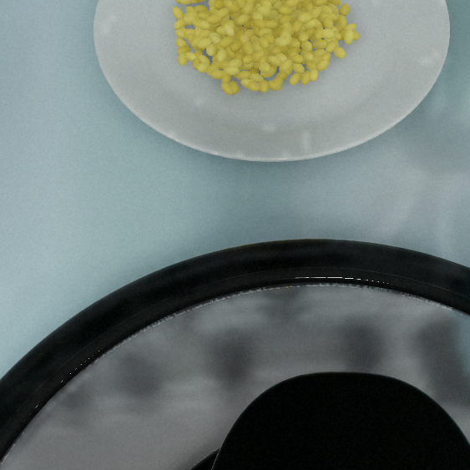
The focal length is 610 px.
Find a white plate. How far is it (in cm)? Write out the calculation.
Position in the image: (341, 107)
Edges: (93, 30), (449, 30)
Apparent size = 449 - 93 = 356 px
Physical size ≈ 15.1 cm
Depth = focal length * physical size / apparent size = 610 * 15.1 / 356 = 25.9 cm
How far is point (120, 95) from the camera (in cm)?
24.2
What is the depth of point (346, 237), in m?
0.236
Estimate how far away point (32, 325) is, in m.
0.221
